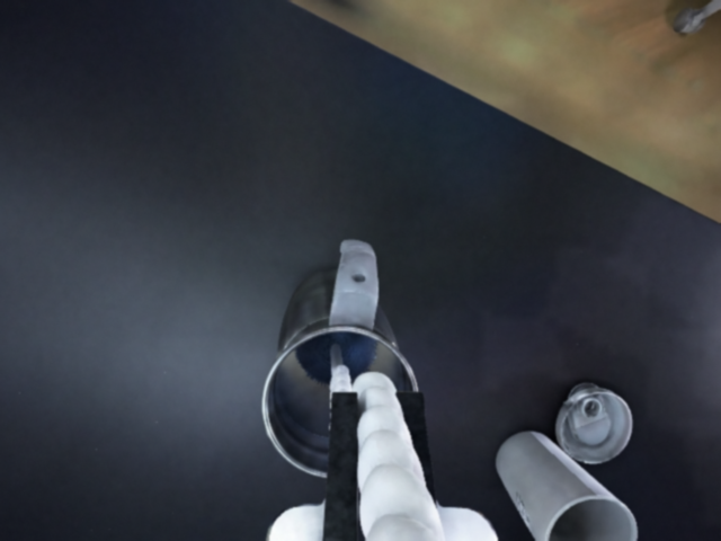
Measured from the camera, the plastic lid @ (603, 435) is 48.4cm away.
The depth of the white mug @ (546, 485) is 39.1cm.
From the lens, the spot at pixel (276, 95) is about 42.1cm away.
The estimated depth of the spot at pixel (211, 99) from the camera is 41.6cm.
A string stretched from the spot at pixel (293, 113) to the white mug @ (546, 485) would measure 43.5cm.
The depth of the spot at pixel (183, 294) is 43.6cm.
The camera sees the spot at pixel (403, 147) at a depth of 43.7cm.
